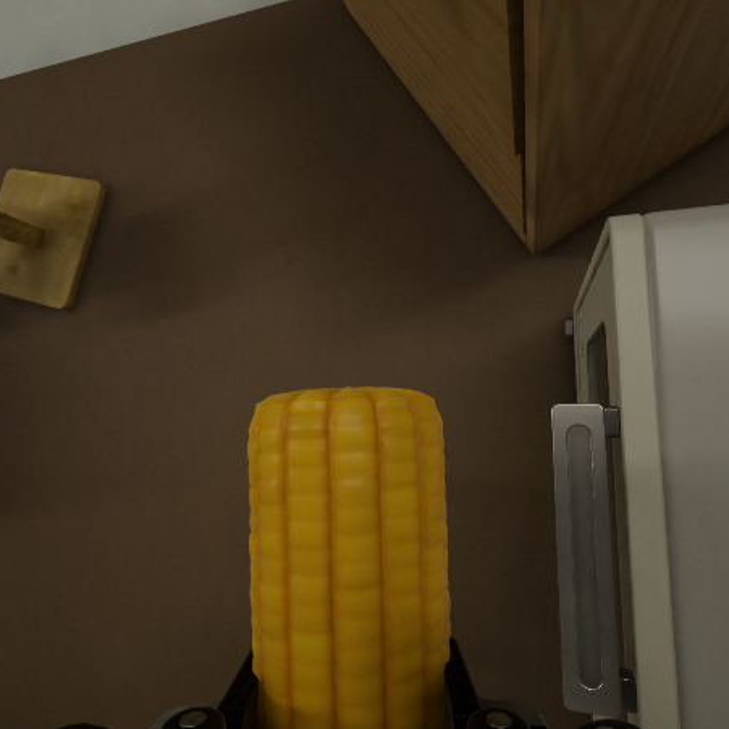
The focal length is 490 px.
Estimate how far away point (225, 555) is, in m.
0.472
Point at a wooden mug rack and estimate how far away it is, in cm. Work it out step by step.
Position in the image: (15, 257)
Endpoints: (9, 295), (42, 173)
Size in pixels = √((42 − 9)² + (295 − 173)²) = 126 px
Physical size ≈ 15.3 cm
Depth = focal length × physical size / size in pixels = 490 × 15.3 / 126 = 59.5 cm
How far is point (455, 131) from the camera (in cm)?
40.5
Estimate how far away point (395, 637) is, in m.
0.105
